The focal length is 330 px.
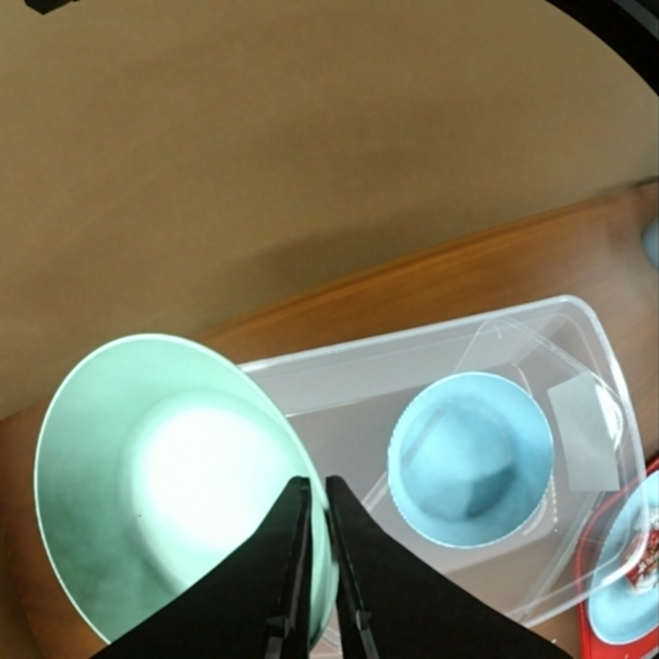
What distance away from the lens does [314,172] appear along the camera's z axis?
19.0cm

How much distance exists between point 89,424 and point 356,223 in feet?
0.730

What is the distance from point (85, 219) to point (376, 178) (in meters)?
0.193

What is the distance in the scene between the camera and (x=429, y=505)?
0.709 feet

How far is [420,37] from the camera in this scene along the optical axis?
120 millimetres

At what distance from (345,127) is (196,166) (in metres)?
0.088

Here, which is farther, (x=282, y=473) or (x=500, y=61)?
(x=500, y=61)

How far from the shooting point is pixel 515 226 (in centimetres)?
31.4

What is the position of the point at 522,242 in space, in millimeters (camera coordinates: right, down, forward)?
(211, -94, 306)

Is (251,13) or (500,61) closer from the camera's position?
(251,13)

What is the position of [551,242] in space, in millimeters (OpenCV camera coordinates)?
(251, -99, 303)

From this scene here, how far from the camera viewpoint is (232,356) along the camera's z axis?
0.954 feet

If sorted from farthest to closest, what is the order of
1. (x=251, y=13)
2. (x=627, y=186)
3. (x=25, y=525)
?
1. (x=627, y=186)
2. (x=25, y=525)
3. (x=251, y=13)

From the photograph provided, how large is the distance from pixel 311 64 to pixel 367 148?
0.233ft

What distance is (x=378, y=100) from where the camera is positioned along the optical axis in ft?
0.504

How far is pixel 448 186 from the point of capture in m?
0.240

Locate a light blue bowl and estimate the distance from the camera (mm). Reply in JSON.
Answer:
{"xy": [509, 434], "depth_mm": 225}

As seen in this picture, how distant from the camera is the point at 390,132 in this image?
17.8 centimetres
